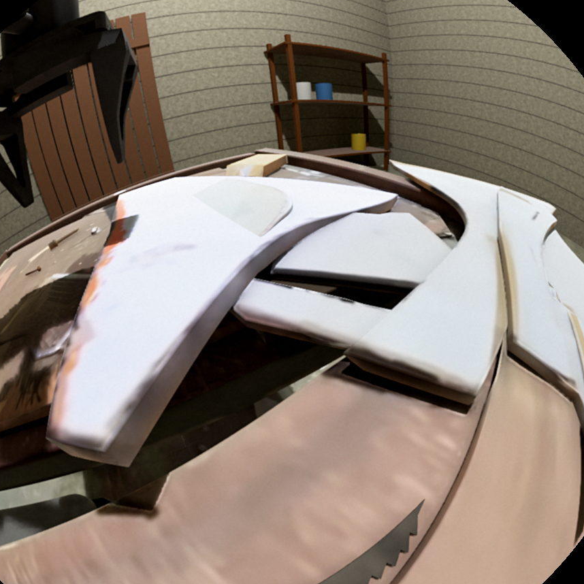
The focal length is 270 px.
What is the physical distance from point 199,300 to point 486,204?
0.718 feet

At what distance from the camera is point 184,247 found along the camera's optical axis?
10.6cm

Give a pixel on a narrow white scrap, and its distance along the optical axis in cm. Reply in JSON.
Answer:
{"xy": [300, 322], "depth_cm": 7.9}

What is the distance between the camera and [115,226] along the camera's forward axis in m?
0.152

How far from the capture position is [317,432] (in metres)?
0.059

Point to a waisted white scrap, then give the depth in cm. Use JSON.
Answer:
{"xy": [453, 337], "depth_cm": 7.0}

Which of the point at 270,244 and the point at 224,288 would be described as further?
the point at 270,244

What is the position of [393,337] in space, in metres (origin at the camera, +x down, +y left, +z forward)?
(0.013, -0.029, 0.072)

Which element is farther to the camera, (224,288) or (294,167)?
(294,167)

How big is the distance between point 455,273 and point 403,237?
4.1 cm

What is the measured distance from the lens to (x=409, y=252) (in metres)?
0.117

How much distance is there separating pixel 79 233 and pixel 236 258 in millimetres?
298

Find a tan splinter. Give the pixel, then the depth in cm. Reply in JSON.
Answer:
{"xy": [572, 319], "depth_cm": 6.4}

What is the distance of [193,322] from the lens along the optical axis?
0.062m

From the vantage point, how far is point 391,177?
0.810 ft

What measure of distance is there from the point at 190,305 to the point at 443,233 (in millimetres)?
178

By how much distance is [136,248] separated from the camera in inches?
4.31

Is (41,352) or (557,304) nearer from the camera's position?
(557,304)

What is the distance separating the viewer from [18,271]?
19.7 cm

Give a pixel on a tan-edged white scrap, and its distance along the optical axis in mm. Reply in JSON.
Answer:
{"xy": [538, 331], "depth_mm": 61}

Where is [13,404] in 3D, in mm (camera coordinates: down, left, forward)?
(53, 135, 69)
